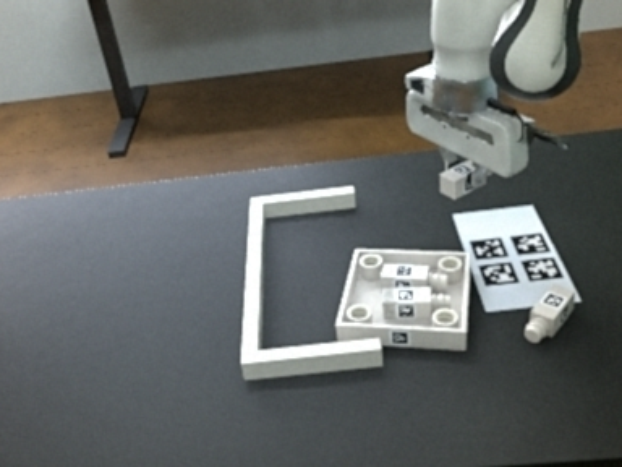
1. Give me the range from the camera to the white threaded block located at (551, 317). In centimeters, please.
93.8
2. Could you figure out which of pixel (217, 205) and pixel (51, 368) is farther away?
pixel (217, 205)
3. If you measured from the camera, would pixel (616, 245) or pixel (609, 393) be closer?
pixel (609, 393)
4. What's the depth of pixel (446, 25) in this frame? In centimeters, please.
93.2
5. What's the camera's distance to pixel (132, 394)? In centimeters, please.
95.2
